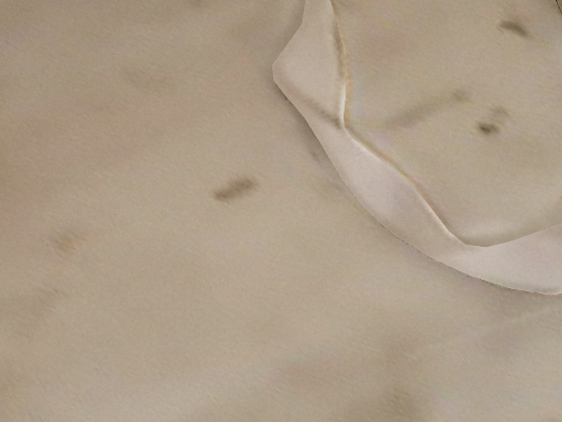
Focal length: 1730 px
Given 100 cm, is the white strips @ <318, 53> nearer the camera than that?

Yes

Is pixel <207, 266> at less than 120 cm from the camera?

Yes

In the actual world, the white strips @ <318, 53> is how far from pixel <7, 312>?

16 cm

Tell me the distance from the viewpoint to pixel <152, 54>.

69 cm

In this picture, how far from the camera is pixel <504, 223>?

65 cm

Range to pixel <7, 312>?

65 cm

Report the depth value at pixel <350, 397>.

62 cm

